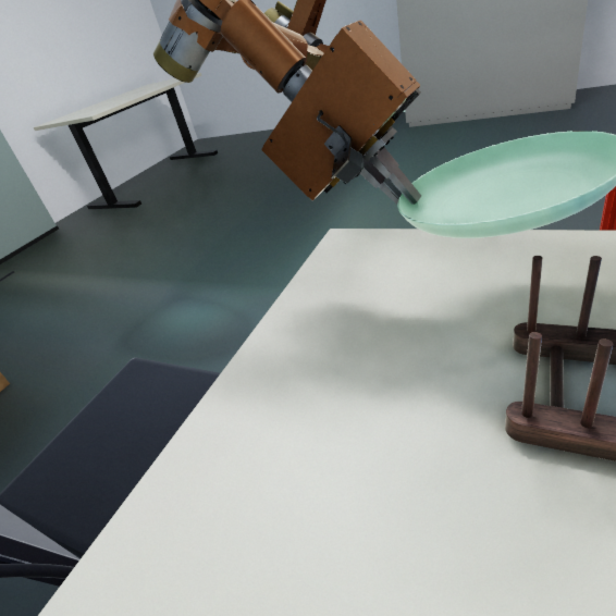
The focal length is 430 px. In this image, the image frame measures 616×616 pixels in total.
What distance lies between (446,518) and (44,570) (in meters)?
0.448

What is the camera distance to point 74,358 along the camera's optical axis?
1904mm

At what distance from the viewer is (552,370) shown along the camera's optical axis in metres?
0.368

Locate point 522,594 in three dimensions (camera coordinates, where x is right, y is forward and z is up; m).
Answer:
(0.126, 0.261, -0.168)

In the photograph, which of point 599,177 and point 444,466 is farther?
point 599,177

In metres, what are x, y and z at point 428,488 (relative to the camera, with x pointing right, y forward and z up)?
(0.088, 0.323, -0.132)

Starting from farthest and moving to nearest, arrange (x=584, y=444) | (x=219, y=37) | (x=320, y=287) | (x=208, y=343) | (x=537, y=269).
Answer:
1. (x=208, y=343)
2. (x=320, y=287)
3. (x=219, y=37)
4. (x=537, y=269)
5. (x=584, y=444)

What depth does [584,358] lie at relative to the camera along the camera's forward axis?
1.261 feet

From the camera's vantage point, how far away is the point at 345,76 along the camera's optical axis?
0.393 metres

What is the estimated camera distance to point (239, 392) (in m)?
0.443

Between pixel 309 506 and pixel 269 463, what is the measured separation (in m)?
0.054

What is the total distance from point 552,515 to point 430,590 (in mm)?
95

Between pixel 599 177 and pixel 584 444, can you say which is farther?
pixel 599 177

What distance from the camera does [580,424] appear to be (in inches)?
12.49

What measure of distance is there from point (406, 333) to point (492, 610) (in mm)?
253

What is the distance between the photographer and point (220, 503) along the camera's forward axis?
1.136ft

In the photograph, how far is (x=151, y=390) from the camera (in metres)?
0.954

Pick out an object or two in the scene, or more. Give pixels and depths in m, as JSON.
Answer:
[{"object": "wooden dish rack", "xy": [584, 343], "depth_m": 0.377}, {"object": "green plate", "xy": [453, 202], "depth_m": 0.449}]
